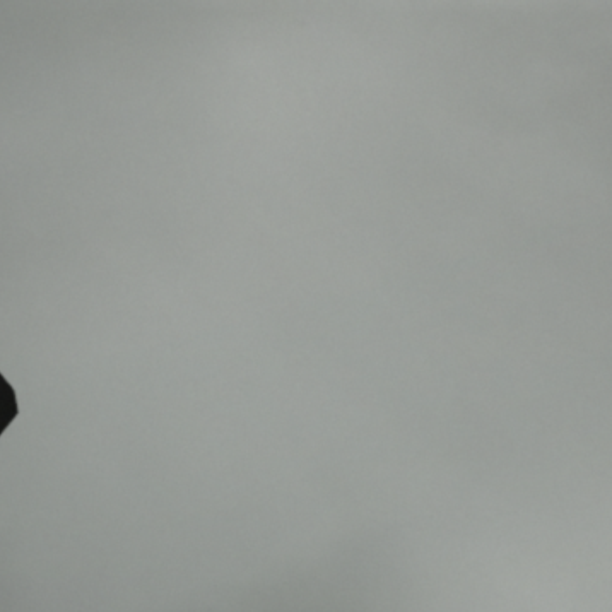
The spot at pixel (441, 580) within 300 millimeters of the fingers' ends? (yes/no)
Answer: Yes.
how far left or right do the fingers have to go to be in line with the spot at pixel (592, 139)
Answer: Right 80 millimeters.
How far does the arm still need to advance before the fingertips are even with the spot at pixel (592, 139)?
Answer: About 158 millimeters.
